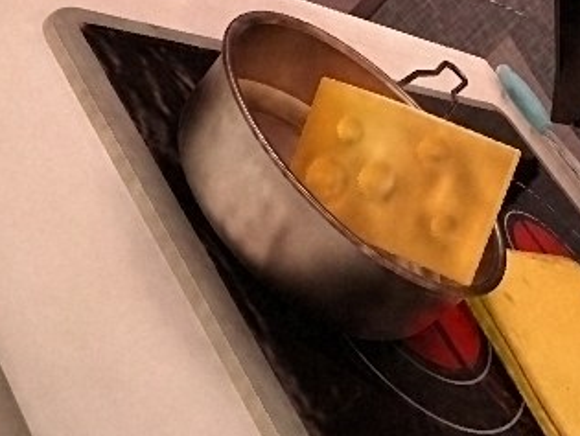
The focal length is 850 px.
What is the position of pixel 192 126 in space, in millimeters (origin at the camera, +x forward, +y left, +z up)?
(209, 23, 22)

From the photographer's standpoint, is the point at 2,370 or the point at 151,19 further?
the point at 151,19

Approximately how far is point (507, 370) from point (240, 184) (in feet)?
0.36

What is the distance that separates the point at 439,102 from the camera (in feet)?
1.24

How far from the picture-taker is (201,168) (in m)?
0.20

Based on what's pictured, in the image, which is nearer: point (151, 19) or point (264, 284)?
point (264, 284)

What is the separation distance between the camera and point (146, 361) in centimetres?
17.3

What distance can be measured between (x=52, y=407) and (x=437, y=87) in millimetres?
292

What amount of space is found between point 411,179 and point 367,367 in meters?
0.05

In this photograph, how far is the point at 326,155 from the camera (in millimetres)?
218

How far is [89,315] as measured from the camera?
172mm

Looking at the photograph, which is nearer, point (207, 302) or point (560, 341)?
point (207, 302)

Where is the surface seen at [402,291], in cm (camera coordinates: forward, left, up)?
(19.7, -2.6, -1.7)

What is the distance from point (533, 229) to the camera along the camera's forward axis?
0.35m

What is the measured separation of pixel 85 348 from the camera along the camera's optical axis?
0.544 feet

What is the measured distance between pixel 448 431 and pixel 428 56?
0.838 ft

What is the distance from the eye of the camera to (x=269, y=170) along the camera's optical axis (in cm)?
18.9

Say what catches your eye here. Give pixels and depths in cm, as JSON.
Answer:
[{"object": "cheese", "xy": [359, 173], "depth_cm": 21.4}]
